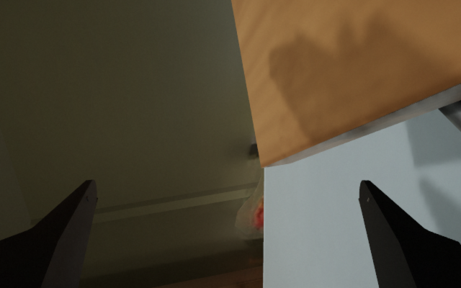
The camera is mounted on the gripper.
### tcp to the spot at pixel x=265, y=11 along the approach axis, how far
Report lengths in meters.
0.032 metres

### how about the spot at pixel x=258, y=68, up or down from the tool axis in the gripper cam?
[A] down
[B] up
[B] up

### Which way should I jog the tool to line it up with the spot at pixel x=287, y=130, left or right?
[A] left
[B] right
[B] right

### Within 0.021 metres, is the end effector aimed at the spot at pixel x=265, y=11?
[A] Yes
[B] No
[B] No

